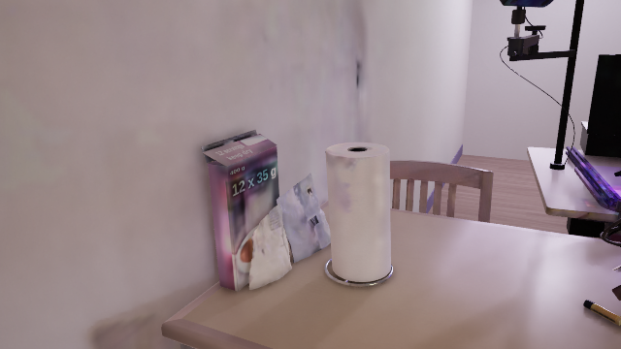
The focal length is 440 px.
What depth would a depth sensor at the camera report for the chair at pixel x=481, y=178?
approx. 1.386 m
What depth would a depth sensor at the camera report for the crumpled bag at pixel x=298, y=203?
approx. 1.068 m
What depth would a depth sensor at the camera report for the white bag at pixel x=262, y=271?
approx. 0.947 m
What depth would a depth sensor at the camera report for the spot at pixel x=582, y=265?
approx. 1.005 m
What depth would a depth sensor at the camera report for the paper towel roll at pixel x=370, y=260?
approx. 0.929 m
